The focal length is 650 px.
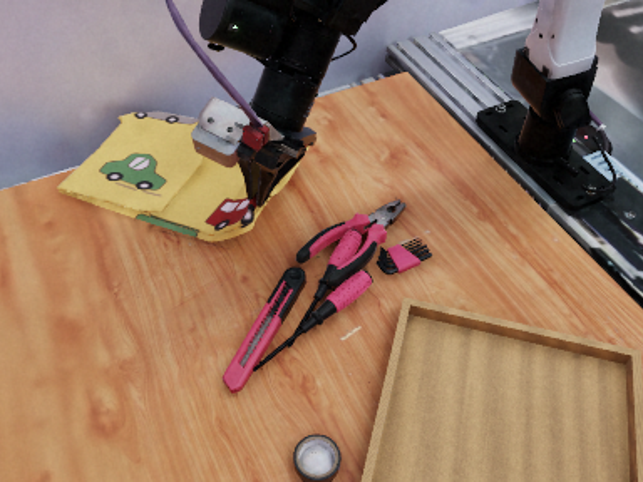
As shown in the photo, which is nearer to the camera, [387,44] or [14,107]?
[14,107]

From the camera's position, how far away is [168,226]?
2.493 ft

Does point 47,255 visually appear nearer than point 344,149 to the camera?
Yes

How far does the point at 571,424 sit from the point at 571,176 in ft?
1.098

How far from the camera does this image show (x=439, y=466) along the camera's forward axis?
575 mm

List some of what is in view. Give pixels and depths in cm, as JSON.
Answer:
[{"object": "wooden tray wall", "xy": [617, 350], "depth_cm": 63.7}]

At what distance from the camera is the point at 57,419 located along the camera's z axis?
0.603 meters

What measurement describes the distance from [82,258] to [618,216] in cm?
63.1

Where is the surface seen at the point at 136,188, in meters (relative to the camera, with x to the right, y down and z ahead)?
(-0.228, -0.065, 0.792)

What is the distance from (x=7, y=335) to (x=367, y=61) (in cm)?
66.6

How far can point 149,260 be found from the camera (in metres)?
0.731

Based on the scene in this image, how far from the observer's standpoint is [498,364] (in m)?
0.644

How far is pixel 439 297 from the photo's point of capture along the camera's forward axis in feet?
2.316

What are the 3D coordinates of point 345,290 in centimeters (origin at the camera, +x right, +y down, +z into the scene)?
(2.5, 5.2, 68.1)

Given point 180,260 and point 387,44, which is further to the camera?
point 387,44

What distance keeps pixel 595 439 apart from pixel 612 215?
0.997ft

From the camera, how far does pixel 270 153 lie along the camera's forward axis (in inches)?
23.45

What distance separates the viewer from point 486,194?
80.9cm
